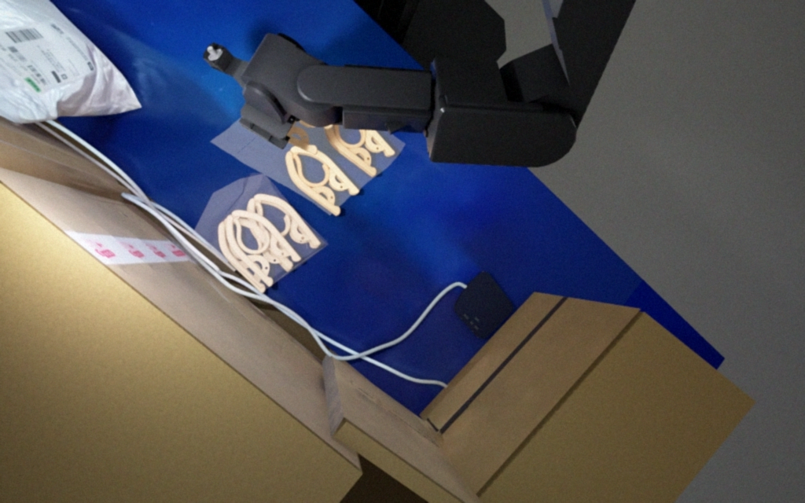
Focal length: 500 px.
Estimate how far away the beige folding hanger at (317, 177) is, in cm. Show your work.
Actual span: about 6.7 cm
Endpoints: (305, 191), (333, 162)
Span in pixels = sqrt((333 - 305)^2 + (191 - 162)^2) = 40 px
Distance = focal length * actual span / span in pixels = 500 * 6.7 / 40 = 83.8 cm
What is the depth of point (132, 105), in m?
0.787
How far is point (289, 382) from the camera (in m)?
0.584
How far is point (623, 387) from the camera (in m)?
0.614
